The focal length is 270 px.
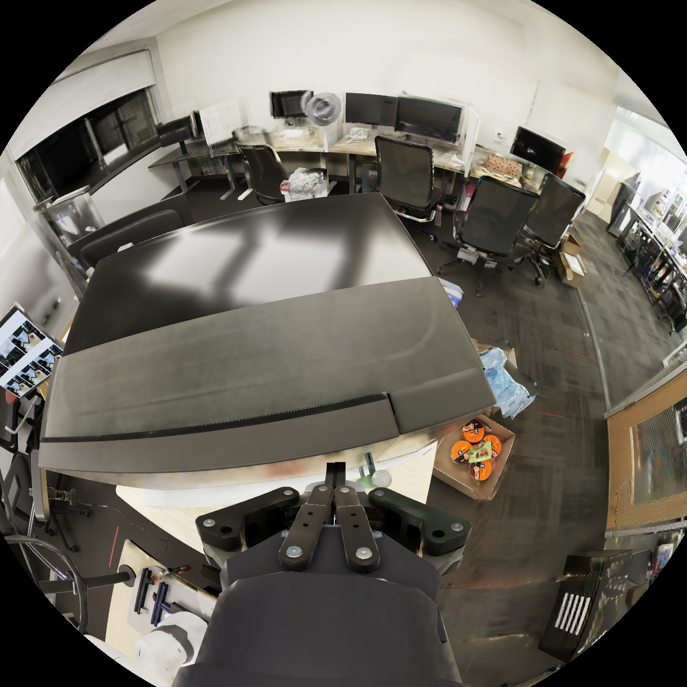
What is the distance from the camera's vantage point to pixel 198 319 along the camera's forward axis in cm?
21.1

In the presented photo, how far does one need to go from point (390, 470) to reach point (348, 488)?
590 millimetres

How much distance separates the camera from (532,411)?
1.506 meters

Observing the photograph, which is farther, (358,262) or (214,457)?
(358,262)

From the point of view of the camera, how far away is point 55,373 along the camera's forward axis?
178 millimetres

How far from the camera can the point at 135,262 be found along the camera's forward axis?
25.8 centimetres

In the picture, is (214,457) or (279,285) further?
(279,285)

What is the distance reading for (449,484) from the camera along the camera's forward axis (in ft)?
4.267

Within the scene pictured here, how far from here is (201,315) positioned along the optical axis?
0.213m

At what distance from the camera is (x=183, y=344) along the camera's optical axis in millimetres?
198

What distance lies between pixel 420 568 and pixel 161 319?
0.866ft

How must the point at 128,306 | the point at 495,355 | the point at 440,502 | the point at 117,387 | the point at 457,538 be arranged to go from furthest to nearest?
the point at 495,355 → the point at 440,502 → the point at 128,306 → the point at 117,387 → the point at 457,538

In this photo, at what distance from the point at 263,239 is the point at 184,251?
0.320 ft

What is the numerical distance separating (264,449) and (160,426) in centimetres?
8.7

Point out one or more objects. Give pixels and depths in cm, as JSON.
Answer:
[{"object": "black microwave oven", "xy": [268, 396], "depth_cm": 17.7}]

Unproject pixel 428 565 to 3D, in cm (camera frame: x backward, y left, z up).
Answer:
(-7.3, -3.2, -8.3)

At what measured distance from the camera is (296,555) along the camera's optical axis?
75 mm

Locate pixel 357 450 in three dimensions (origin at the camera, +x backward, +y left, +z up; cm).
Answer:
(-17.1, -0.9, -7.1)
